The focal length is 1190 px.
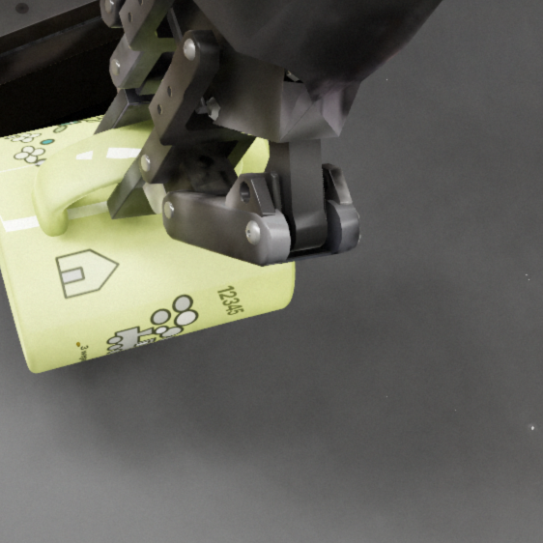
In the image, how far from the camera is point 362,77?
0.278 meters

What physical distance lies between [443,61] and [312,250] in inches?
12.81

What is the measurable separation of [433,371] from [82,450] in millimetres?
158

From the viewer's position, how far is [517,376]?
544mm

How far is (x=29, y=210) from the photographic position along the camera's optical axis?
1.283ft

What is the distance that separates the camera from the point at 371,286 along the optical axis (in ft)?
1.802

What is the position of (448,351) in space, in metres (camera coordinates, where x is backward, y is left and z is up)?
(-0.543, -0.081, -0.037)

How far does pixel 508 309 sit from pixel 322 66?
1.028ft

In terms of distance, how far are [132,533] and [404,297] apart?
0.161 m

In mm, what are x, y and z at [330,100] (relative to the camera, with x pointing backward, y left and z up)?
(-282, -14, 41)

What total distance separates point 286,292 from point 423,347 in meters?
0.134

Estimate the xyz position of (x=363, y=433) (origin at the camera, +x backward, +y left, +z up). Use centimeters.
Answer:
(-52.4, -4.1, -7.1)

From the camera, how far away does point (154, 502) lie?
0.500m

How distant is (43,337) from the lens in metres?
0.401

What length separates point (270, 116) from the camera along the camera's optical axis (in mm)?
283

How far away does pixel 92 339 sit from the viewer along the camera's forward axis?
1.347 feet

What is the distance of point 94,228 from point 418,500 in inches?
8.13

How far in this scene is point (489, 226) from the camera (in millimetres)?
569

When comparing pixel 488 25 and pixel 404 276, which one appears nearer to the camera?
pixel 404 276
